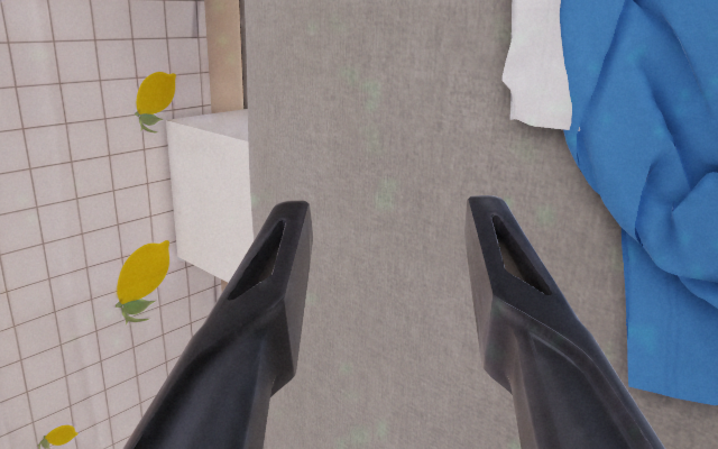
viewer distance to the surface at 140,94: 80.8 centimetres
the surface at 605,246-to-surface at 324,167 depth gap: 10.8 centimetres
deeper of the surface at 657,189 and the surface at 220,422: the surface at 657,189
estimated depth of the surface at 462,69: 25.1 centimetres
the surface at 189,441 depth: 6.1 centimetres
